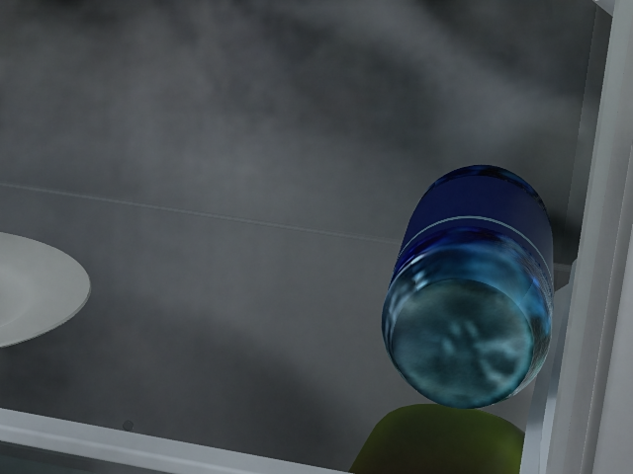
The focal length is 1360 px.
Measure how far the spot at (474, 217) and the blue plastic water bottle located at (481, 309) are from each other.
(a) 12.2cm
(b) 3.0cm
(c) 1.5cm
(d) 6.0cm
(d) 6.0cm
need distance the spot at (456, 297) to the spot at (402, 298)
2.3cm
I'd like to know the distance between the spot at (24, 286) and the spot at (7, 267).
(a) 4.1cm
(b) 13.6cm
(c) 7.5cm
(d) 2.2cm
(d) 2.2cm
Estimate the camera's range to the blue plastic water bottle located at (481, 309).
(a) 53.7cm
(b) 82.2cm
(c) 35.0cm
(a) 53.7cm
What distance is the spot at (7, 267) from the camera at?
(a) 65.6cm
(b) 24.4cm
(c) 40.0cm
(a) 65.6cm
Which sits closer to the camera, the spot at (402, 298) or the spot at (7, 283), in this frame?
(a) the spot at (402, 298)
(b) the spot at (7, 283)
(a) the spot at (402, 298)
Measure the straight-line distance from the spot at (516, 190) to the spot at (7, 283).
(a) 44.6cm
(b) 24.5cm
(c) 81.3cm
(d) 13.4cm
(b) 24.5cm
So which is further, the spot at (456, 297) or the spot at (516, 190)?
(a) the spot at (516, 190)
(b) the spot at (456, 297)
(a) the spot at (516, 190)
